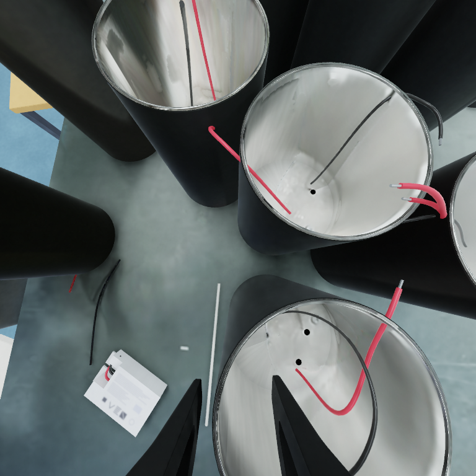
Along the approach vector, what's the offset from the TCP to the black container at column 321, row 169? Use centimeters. 10.9 cm
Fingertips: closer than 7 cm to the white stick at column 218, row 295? no
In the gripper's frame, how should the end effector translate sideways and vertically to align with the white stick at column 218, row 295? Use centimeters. 2.4 cm left / 2.7 cm down
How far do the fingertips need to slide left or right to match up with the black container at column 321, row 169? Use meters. 0.081 m right
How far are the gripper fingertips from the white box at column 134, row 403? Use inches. 7.3 in
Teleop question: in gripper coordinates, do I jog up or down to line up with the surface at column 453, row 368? down
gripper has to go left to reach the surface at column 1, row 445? yes
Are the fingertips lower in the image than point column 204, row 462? no
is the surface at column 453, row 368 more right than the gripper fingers yes
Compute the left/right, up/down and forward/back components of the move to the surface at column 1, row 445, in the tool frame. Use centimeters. 27.0 cm left / 18.4 cm down / 8.0 cm forward
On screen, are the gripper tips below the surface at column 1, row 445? no
